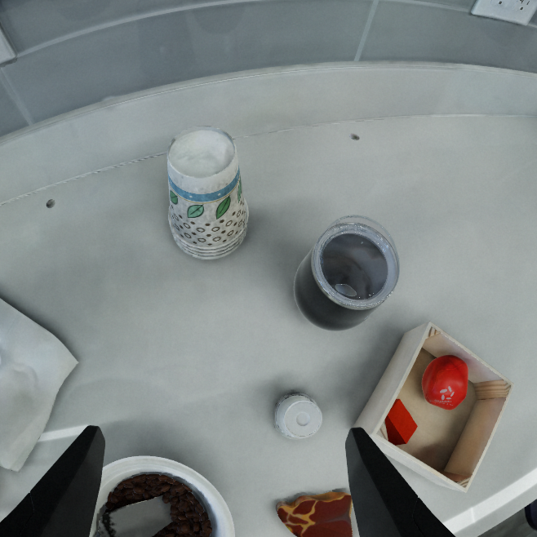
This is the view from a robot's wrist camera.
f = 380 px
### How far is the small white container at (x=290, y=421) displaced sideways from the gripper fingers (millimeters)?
54 right

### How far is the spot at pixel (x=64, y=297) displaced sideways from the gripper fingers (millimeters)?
201 left

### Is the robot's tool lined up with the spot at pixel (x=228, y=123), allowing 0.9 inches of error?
nope

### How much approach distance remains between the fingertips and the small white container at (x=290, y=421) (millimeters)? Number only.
145

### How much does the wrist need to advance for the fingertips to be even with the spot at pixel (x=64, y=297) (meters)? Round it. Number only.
0.28

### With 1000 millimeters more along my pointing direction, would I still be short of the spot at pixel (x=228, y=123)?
nope

